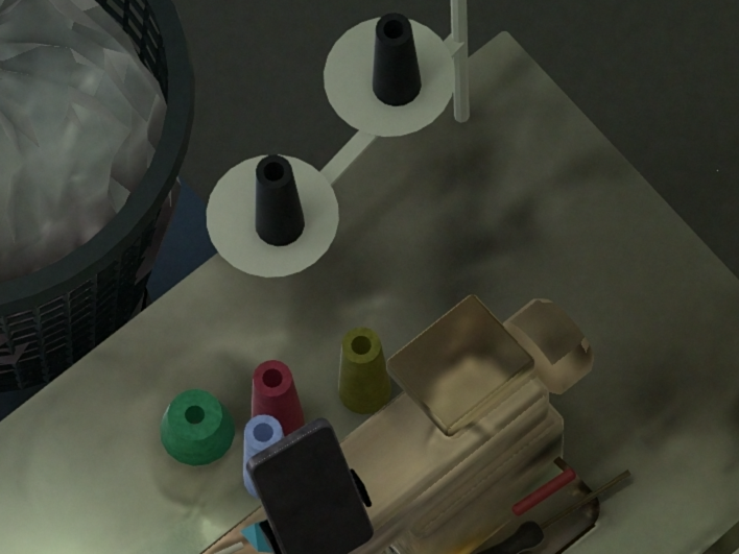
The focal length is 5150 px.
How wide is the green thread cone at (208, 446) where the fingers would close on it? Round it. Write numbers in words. seven centimetres
